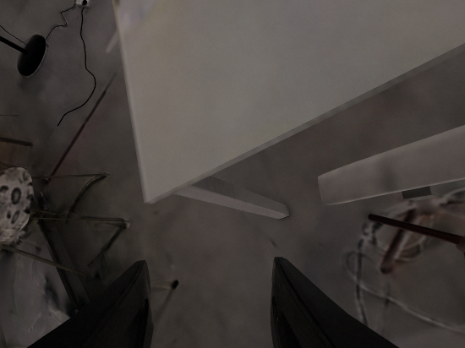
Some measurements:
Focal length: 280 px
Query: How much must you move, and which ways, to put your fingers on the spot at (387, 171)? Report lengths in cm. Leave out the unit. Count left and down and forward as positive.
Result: [-8.9, -1.4, 5.4]
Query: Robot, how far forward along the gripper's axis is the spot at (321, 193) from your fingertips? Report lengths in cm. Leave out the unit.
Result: 9.2
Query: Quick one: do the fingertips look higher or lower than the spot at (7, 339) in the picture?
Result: higher
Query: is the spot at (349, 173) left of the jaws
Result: no
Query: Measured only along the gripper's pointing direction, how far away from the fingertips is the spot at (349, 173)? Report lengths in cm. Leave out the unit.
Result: 7.3
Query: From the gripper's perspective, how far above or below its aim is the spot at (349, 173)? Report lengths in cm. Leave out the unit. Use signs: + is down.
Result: -0.4
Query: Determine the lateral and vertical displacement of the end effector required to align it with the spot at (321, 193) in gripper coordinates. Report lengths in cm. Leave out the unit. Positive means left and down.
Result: [-7.5, 2.0]
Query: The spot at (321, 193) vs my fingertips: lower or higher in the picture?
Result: higher
